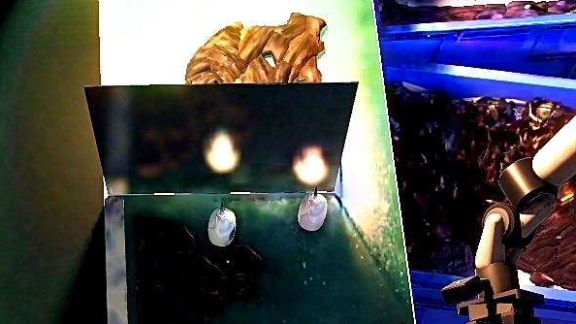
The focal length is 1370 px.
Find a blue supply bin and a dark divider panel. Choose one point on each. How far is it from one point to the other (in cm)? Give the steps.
Blue supply bin: pixel (417, 80), depth ≈ 241.1 cm
Dark divider panel: pixel (208, 122), depth ≈ 178.2 cm
Gap across the image ≈ 37.7 cm
Depth gap = 241.1 - 178.2 = 62.9 cm
Total distance = sqrt(gap across the image^2 + depth gap^2) = sqrt(37.7^2 + 62.9^2) = 73.3 cm
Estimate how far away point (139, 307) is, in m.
1.958
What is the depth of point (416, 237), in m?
2.306
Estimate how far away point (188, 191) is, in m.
2.032
